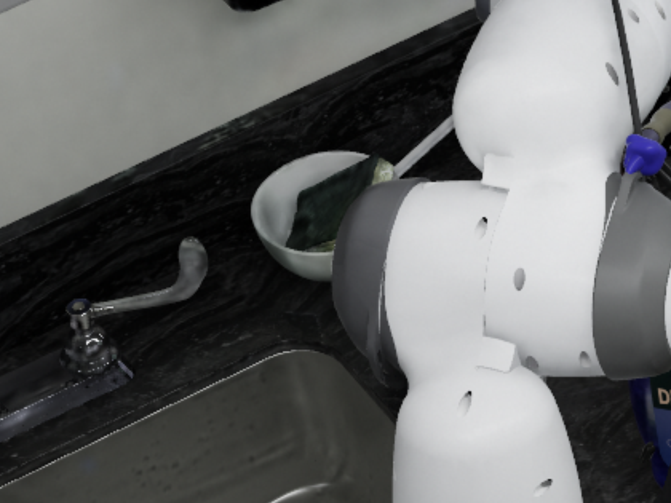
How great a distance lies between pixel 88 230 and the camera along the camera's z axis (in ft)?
12.87

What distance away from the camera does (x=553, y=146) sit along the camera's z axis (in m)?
2.99

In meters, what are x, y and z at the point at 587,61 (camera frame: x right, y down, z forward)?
(0.144, -0.109, 2.995)

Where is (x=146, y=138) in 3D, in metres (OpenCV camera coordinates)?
(-0.142, -0.085, 3.922)

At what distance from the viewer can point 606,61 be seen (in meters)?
3.00

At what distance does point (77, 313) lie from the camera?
3873mm

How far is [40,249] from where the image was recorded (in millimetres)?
3909

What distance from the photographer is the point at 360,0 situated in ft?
12.97

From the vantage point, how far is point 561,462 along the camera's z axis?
2.97 metres

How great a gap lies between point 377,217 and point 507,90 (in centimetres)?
10.6

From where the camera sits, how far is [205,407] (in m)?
3.92

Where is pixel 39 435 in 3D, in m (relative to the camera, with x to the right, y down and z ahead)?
(-0.220, 0.136, 3.879)

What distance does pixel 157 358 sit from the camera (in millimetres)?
3923

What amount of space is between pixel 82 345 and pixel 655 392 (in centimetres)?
47.2
